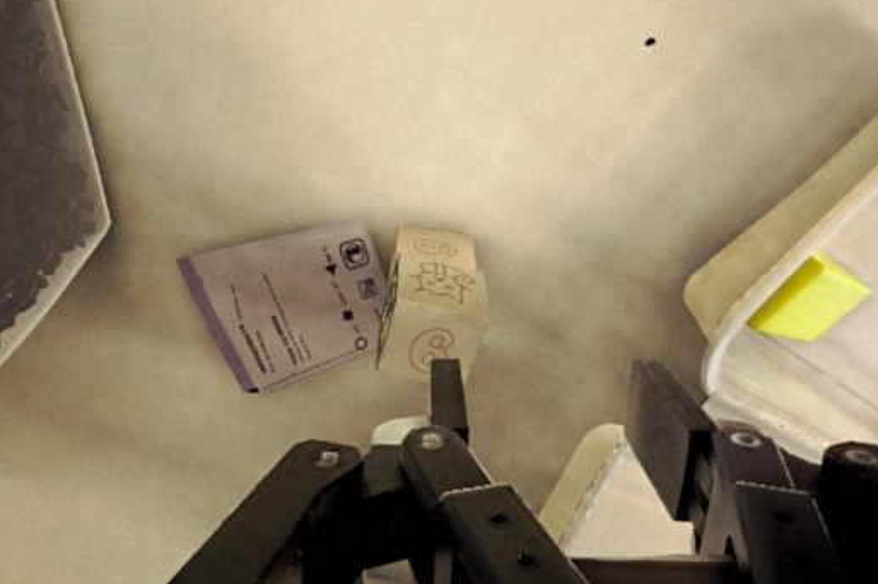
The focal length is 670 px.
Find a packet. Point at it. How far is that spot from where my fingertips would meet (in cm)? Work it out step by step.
Where the fingertips would meet: pixel (540, 393), depth ≈ 17.2 cm
Packet: pixel (250, 289), depth ≈ 26.6 cm
Forward = object depth - fingertip depth = 26.6 - 17.2 = 9.4 cm
Right of the fingertips ≈ -10.0 cm
Down from the fingertips ≈ -3.2 cm
Straight-line distance = √(forward² + right² + down²) = √(9.4² + (-10.0)² + (-3.2)²) = 14.1 cm
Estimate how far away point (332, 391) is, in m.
0.303
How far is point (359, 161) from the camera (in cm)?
24.2
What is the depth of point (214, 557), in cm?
9.2
